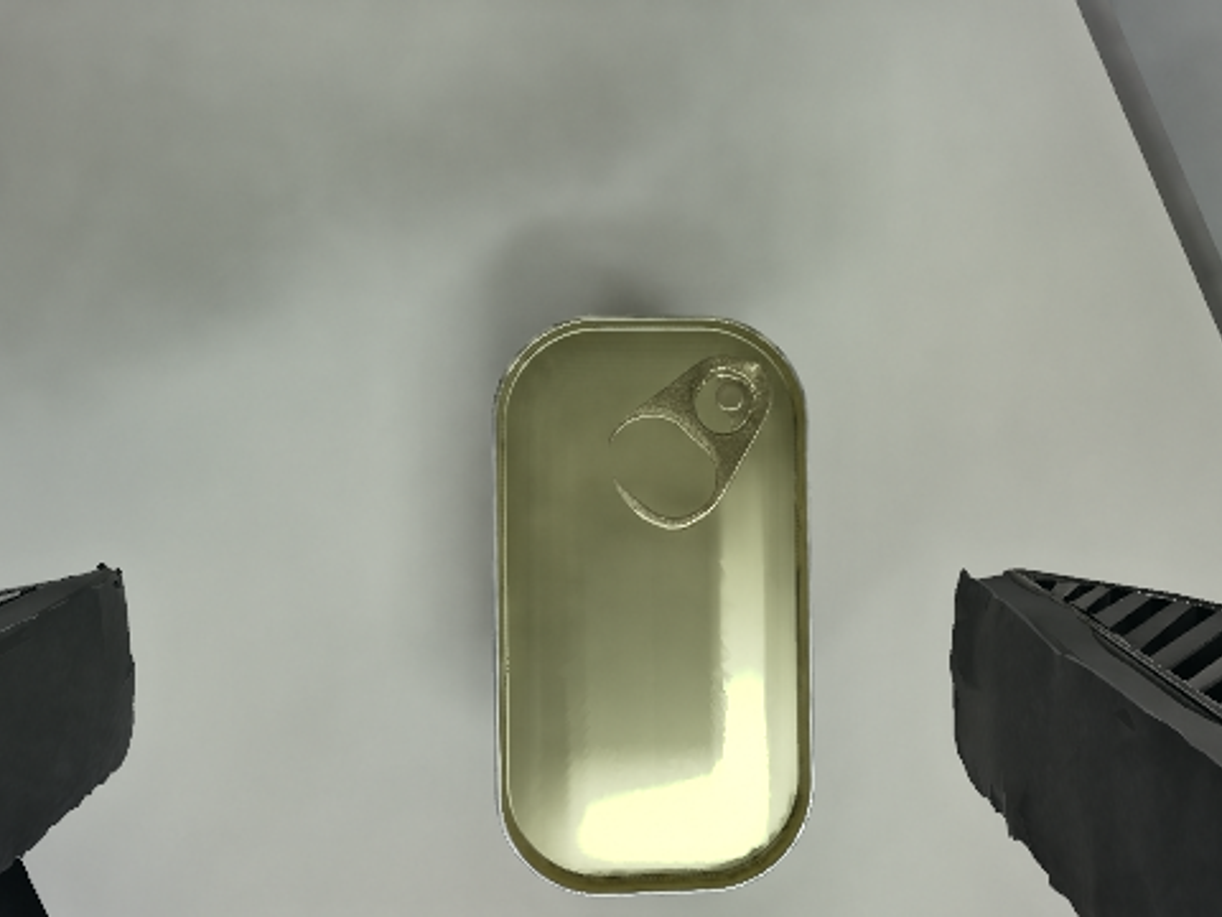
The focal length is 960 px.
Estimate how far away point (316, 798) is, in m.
0.211
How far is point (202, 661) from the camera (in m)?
0.210
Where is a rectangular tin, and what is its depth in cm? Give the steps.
Pixel: (589, 612)
Opposite edges: (649, 316), (656, 896)
Apparent size = √((656 − 649)² + (896 − 316)²) = 580 px
True size ≈ 10.2 cm
Depth = focal length × true size ÷ apparent size = 960 × 10.2 ÷ 580 = 16.9 cm
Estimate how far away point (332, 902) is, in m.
0.211
